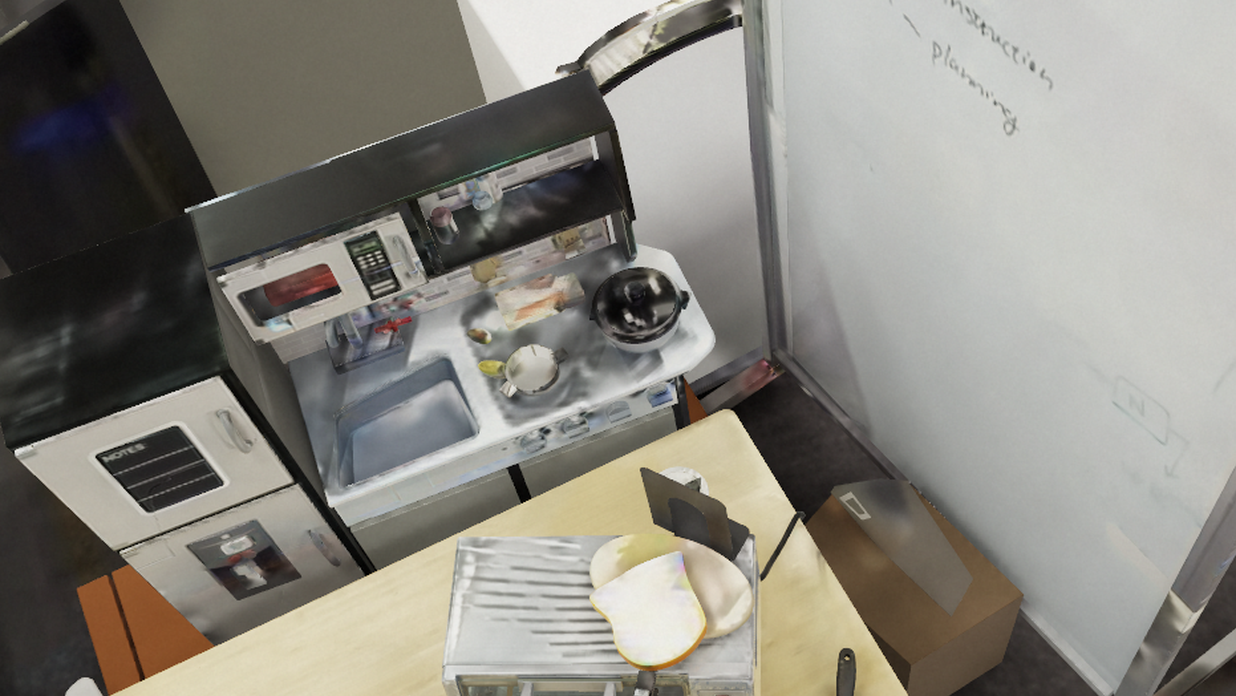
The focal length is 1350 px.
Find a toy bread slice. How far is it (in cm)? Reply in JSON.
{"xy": [655, 594], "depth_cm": 165.4}
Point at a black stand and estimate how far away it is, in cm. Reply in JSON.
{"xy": [712, 523], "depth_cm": 164.5}
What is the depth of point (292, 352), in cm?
219.8
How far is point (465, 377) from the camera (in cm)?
215.2
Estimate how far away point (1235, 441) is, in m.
1.756
